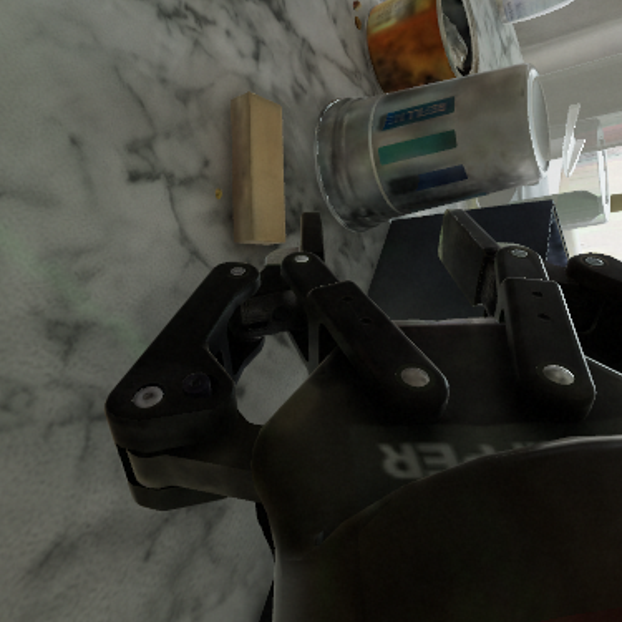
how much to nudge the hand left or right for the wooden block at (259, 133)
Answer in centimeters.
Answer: It comes to 5.2 cm left.
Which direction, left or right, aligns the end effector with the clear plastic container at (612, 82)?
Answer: My answer: right.
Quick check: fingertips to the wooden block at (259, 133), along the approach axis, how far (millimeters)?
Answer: 66 mm along the approach axis.
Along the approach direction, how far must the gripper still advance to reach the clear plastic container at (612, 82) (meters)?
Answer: Approximately 0.051 m.
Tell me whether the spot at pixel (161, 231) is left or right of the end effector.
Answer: Left, judging by the image.
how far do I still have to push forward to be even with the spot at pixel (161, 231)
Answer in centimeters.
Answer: 1.5 cm ahead.
